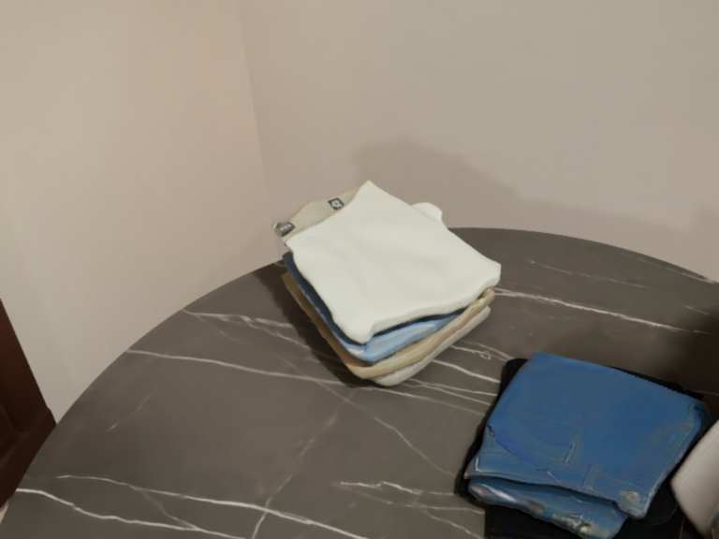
* **foreground pick, the surface at (217, 256) vs the blue denim shorts at (572, 452):** the blue denim shorts at (572, 452)
* **the folded white garment at (387, 263) camera distance:** 1.3 meters
* **farther item, the surface at (71, 327) vs the surface at (462, 271):** the surface at (71, 327)
